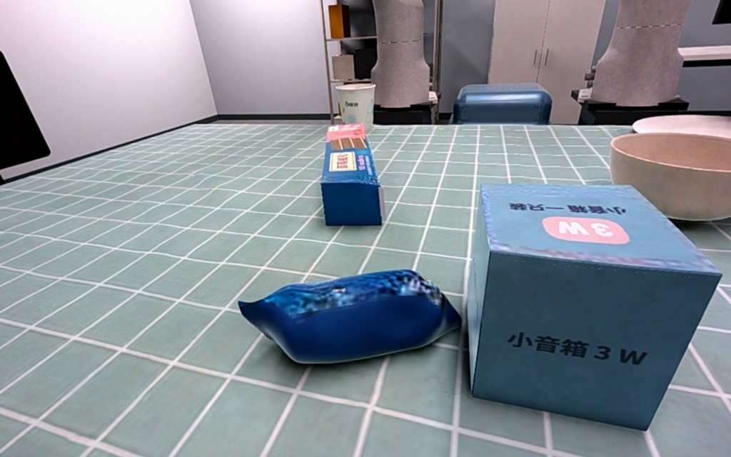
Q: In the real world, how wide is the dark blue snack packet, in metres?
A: 0.044 m.
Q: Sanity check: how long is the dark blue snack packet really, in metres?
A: 0.104 m.
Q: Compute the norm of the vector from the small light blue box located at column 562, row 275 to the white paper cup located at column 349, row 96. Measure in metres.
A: 0.563 m.
